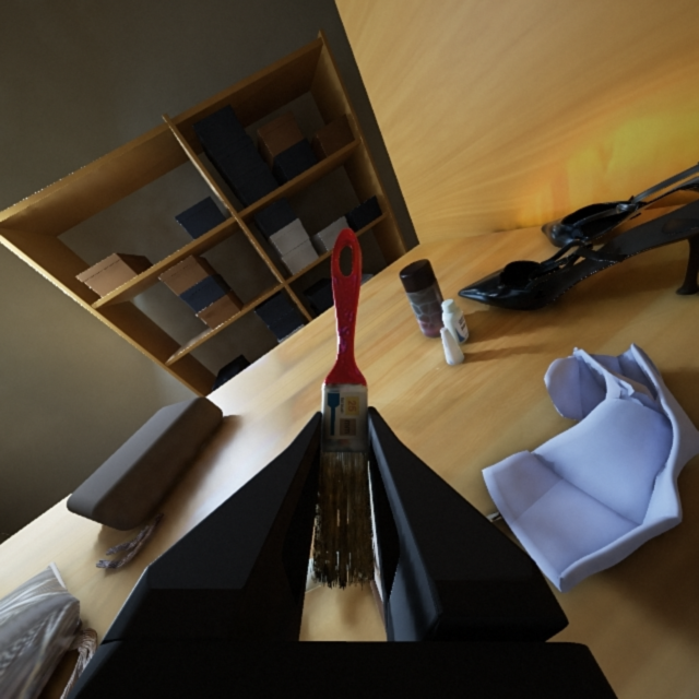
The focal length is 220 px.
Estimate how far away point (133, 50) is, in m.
1.039
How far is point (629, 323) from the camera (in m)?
0.232
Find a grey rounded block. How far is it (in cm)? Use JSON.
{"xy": [177, 440], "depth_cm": 44.9}
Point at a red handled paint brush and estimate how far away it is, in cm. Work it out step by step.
Location: (345, 429)
Edges: (344, 229), (344, 589)
Size in the image = 589 - 229 = 360 px
Actual size ≈ 17.7 cm
Distance from the camera = focal length · actual size / size in the image = 220 · 17.7 / 360 = 10.8 cm
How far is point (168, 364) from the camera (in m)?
1.220
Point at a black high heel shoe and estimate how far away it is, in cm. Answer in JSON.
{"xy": [509, 287], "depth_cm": 31.8}
